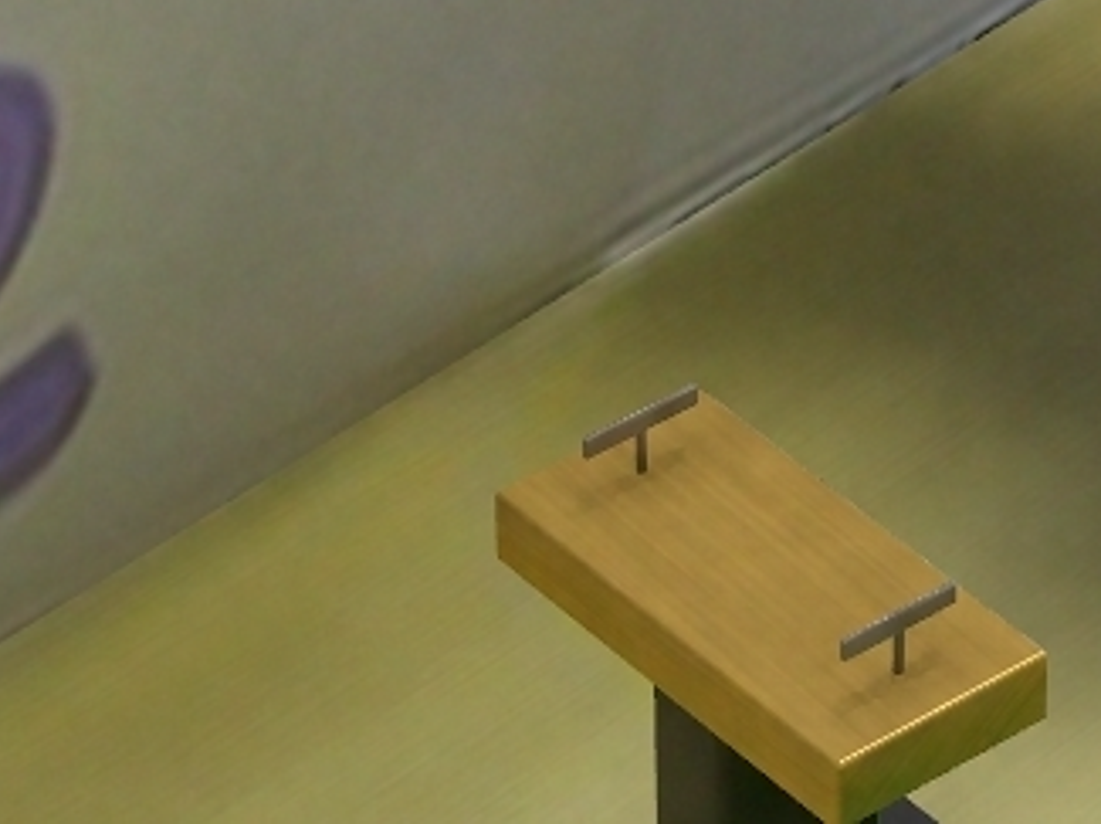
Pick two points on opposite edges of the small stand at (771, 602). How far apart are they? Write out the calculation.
Physical span ≈ 3.5 cm
Edge pixels: (654, 757), (849, 501)
Span in the image = √((849 − 654)² + (757 − 501)²) = 322 px
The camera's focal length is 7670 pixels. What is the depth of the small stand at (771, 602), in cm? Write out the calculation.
Depth = focal length × physical span ÷ span in the image = 7670 × 3.5 ÷ 322 = 83.4 cm
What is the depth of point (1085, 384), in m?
0.960
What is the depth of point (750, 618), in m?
0.824
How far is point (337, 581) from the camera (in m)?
0.930
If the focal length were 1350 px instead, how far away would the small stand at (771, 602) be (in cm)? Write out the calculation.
Depth = focal length × physical span ÷ span in the image = 1350 × 3.5 ÷ 322 = 14.7 cm
